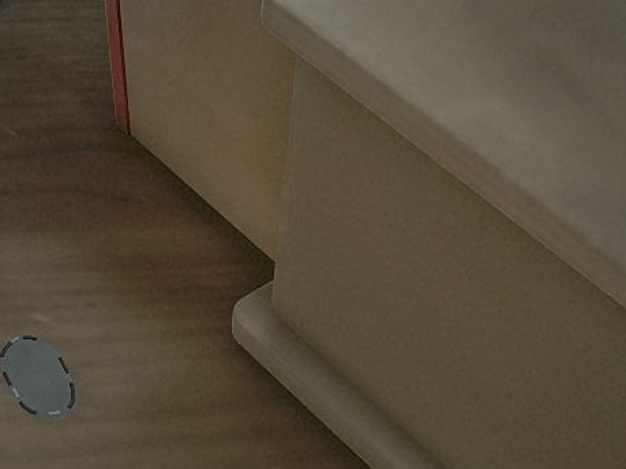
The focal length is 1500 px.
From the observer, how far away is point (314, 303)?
36.7 cm

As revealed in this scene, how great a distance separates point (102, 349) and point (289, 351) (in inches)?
1.91

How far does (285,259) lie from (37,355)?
6.8cm

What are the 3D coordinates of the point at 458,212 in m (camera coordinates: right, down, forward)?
(0.030, -0.005, 0.307)

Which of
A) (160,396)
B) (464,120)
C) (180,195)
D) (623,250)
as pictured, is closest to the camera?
(623,250)

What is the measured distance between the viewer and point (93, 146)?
438 millimetres

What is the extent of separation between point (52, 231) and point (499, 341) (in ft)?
0.487

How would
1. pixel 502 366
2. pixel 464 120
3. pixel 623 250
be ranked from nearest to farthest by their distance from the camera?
pixel 623 250
pixel 464 120
pixel 502 366

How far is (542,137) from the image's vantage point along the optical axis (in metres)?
0.286

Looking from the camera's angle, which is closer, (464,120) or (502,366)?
(464,120)

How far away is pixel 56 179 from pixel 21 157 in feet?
0.045

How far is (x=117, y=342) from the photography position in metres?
0.386

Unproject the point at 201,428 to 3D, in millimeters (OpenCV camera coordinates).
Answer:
(-27, 48, 370)

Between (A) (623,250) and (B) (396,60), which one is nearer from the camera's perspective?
(A) (623,250)

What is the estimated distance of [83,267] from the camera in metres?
0.404

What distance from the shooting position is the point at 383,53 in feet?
0.983

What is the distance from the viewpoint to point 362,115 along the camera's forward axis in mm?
318

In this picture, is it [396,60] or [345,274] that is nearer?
[396,60]

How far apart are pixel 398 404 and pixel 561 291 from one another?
0.250 ft

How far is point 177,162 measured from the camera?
1.390 ft

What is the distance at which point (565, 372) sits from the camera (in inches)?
11.96

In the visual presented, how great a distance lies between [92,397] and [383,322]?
0.258ft

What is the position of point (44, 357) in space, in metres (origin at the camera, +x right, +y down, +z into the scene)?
(-0.068, 0.031, 0.379)
